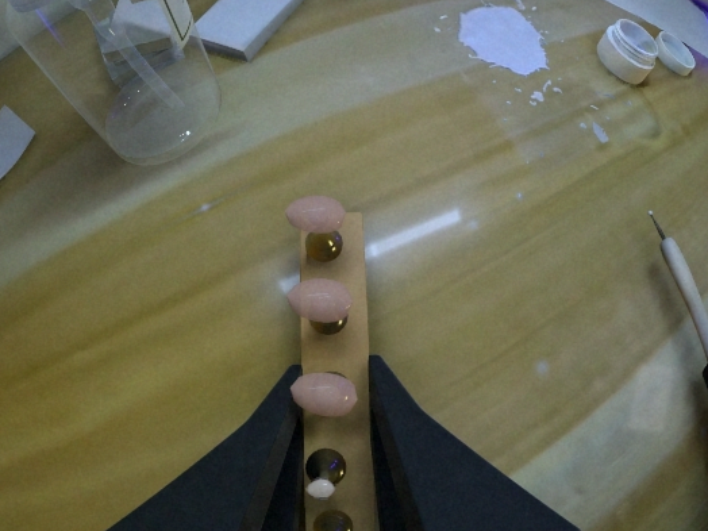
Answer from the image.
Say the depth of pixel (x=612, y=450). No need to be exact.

That's 5 inches.

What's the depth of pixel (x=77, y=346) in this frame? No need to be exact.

Somewhere near 5 inches.

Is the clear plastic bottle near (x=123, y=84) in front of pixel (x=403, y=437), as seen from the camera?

No

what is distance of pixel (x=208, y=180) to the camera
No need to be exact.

6 inches from the camera.

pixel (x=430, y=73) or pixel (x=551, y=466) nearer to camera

Pixel (x=551, y=466) is nearer the lens.

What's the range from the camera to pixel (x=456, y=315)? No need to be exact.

Approximately 5 inches.

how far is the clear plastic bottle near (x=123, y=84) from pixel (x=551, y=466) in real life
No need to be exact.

Around 8 inches.

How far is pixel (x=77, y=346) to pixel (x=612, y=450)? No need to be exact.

They're about 9 inches apart.

